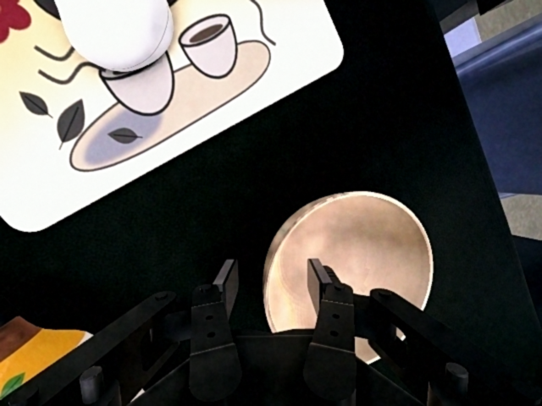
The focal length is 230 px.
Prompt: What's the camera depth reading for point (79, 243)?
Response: about 6.2 in

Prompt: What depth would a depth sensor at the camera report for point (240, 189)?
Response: about 7.0 in

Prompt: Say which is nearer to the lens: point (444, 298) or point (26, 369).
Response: point (26, 369)

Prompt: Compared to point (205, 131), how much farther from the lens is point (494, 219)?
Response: about 3.0 in

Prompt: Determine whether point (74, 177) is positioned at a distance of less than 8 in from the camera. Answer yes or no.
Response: yes

